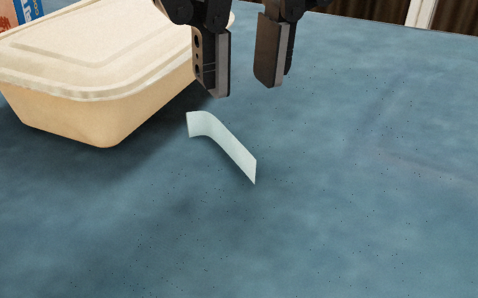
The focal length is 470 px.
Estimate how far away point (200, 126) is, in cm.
32.3
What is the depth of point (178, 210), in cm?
26.3
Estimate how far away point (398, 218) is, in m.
0.266
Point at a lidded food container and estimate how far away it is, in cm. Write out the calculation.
Pixel: (45, 106)
Endpoints: (19, 119), (179, 92)
Size in the image = √((179 - 19)² + (119 - 92)²) = 162 px
Real size ≈ 11.2 cm
Depth = focal length · real size / size in the image = 470 · 11.2 / 162 = 32.5 cm
